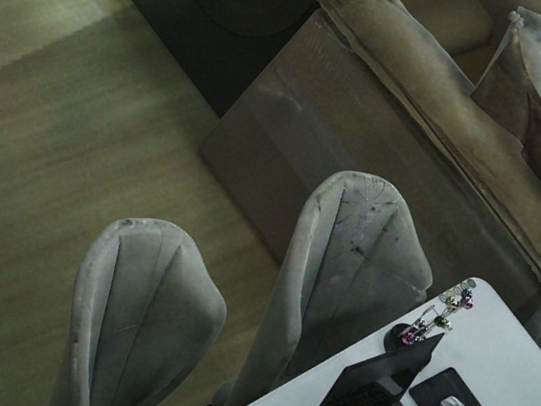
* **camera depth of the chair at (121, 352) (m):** 4.09
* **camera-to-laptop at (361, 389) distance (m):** 4.05
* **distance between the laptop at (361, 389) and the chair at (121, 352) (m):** 0.46
